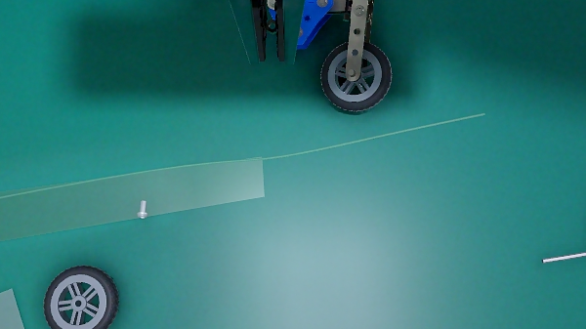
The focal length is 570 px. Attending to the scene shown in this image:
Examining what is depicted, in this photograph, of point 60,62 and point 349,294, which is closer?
point 349,294

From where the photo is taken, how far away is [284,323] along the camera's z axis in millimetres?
278

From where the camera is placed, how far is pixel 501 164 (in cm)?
29.3

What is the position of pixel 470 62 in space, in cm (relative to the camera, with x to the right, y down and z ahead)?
(9.3, -5.3, 30.3)

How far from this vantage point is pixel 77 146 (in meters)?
0.29

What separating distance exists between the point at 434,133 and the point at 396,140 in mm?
20

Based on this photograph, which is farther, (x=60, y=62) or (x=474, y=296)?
(x=60, y=62)

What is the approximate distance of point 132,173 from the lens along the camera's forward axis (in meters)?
0.29

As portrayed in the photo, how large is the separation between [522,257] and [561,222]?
0.03m

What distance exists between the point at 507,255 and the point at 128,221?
0.19 meters

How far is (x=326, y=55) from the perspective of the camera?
11.94 inches

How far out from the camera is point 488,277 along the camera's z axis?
0.28 metres

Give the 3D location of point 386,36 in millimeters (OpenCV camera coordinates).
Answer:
(49, -68, 306)

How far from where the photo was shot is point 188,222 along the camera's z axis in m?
0.29

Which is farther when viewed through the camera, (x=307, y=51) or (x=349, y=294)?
(x=307, y=51)

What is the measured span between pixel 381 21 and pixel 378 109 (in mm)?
49

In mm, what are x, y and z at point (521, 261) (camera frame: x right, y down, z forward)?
(110, 47, 284)

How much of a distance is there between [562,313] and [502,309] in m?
0.03

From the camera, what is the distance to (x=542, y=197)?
0.29m

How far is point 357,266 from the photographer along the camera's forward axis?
0.28 m
